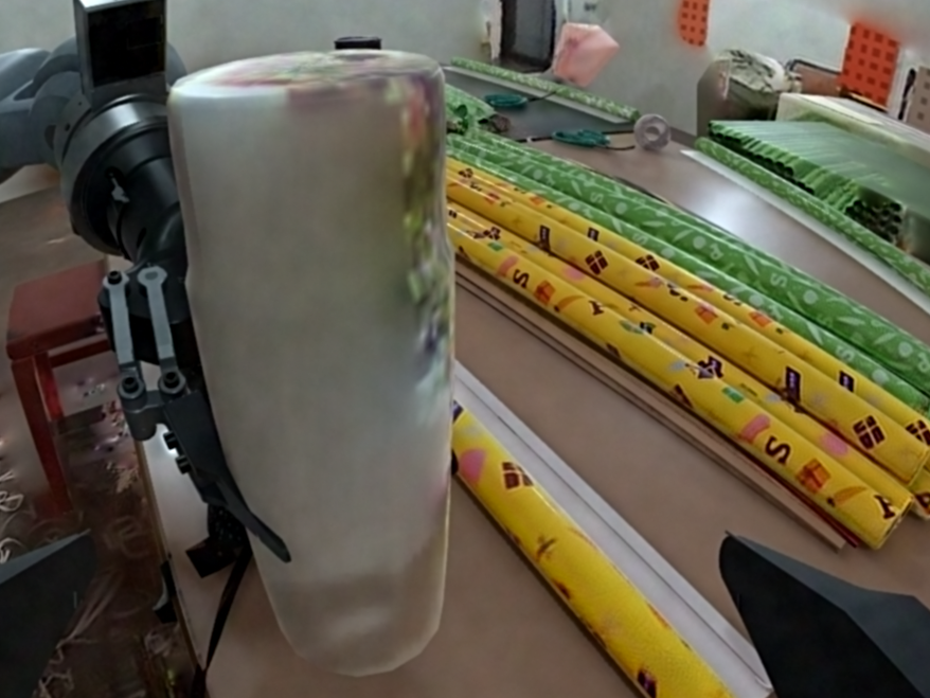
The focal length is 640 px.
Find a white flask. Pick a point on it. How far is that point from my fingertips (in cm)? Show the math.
Where the fingertips would meet: at (404, 518), depth ~ 10.6 cm
White flask: at (364, 244), depth ~ 12.1 cm
Ahead = object depth - fingertip depth = 12.1 - 10.6 = 1.5 cm
Right of the fingertips ~ -0.8 cm
Down from the fingertips ~ -5.0 cm
Straight-line distance = sqrt(ahead**2 + right**2 + down**2) = sqrt(1.5**2 + (-0.8)**2 + (-5.0)**2) = 5.3 cm
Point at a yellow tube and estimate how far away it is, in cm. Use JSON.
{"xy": [838, 404], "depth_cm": 35.5}
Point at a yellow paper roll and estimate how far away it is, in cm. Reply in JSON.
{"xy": [653, 655], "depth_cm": 25.2}
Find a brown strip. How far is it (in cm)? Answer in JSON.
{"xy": [524, 314], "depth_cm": 51.4}
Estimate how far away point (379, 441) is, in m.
0.148
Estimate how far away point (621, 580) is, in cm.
28.3
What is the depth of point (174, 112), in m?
0.112
